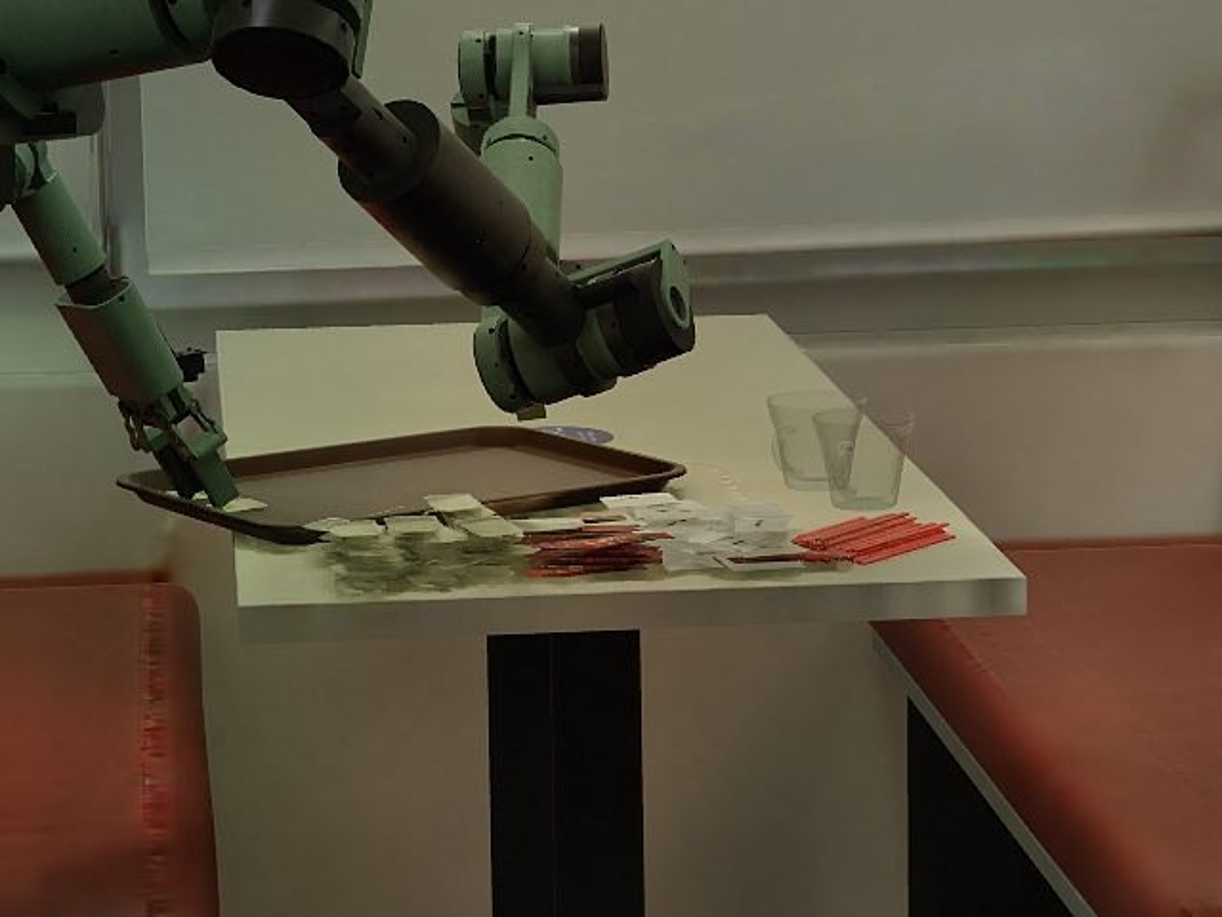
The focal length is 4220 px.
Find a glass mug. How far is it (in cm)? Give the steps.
Location: (873, 465)
Endpoints: (823, 459), (904, 459)
Size in the image = 904 - 823 = 81 px
Actual size ~ 6.7 cm
Depth = focal length * actual size / size in the image = 4220 * 6.7 / 81 = 349.1 cm
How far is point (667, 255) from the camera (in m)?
2.800
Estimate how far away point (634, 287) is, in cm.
275.8
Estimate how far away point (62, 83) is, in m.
2.604
